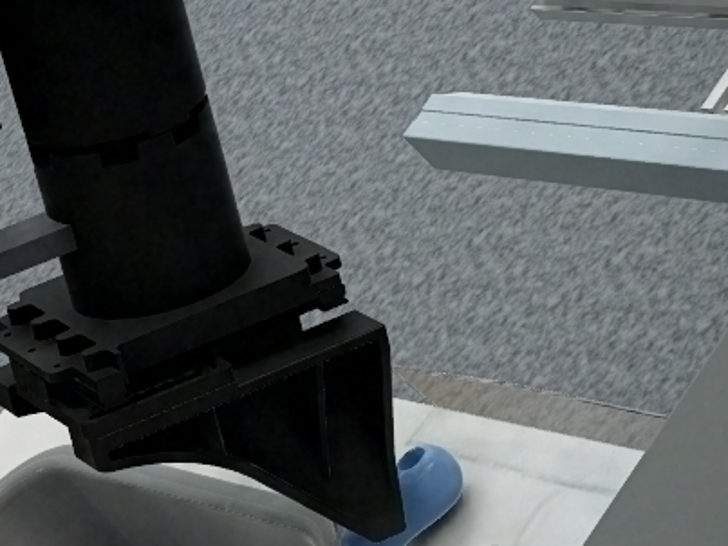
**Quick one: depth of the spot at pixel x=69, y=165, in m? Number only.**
1.13

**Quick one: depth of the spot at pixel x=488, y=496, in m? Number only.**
1.22

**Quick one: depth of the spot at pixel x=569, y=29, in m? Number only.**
2.74

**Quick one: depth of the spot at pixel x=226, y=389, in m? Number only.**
1.14

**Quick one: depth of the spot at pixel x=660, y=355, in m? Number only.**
2.40

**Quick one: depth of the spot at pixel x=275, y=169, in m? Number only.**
2.90

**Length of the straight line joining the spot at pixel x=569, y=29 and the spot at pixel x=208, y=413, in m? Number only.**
1.62

